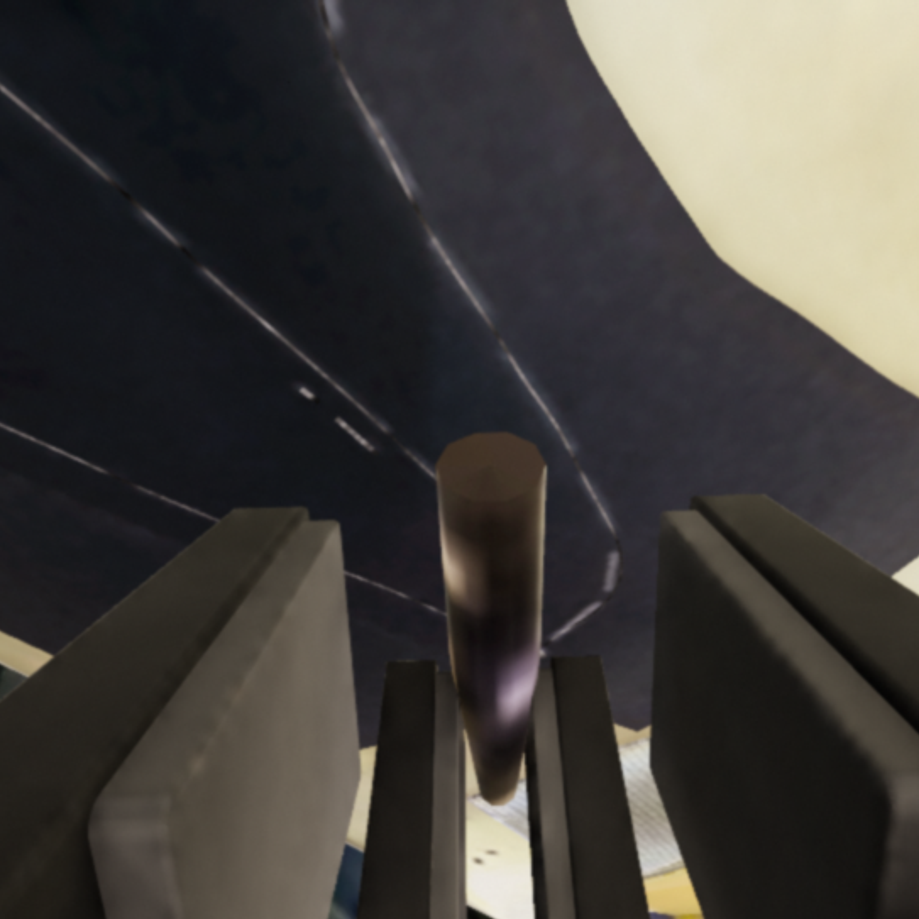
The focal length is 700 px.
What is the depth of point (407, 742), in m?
0.086
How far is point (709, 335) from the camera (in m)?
0.187
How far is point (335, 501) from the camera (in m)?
0.225
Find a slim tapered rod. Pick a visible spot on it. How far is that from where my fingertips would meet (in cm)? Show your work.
Where the fingertips would meet: pixel (503, 649), depth: about 6.5 cm
Slim tapered rod: pixel (486, 628), depth: about 7.6 cm
Ahead = object depth - fingertip depth = 7.6 - 6.5 = 1.1 cm
Right of the fingertips: about -0.2 cm
Down from the fingertips: about 0.0 cm
Distance = sqrt(ahead^2 + right^2 + down^2) = sqrt(1.1^2 + (-0.2)^2 + 0.0^2) = 1.1 cm
